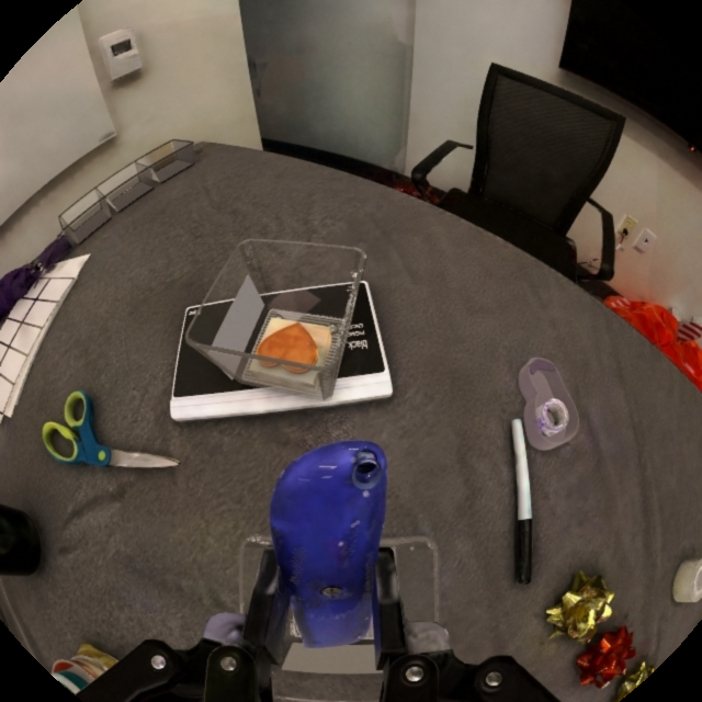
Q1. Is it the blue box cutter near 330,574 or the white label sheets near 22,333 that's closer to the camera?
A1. The nearer one is the blue box cutter.

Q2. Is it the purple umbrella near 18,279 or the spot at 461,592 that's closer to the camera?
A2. The nearer one is the spot at 461,592.

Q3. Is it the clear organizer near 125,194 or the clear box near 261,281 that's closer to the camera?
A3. The nearer one is the clear box.

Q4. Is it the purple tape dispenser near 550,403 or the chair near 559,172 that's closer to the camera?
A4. The nearer one is the purple tape dispenser.

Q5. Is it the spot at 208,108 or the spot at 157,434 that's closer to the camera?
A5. The nearer one is the spot at 157,434.

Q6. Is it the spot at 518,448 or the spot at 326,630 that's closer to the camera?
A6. The nearer one is the spot at 326,630.

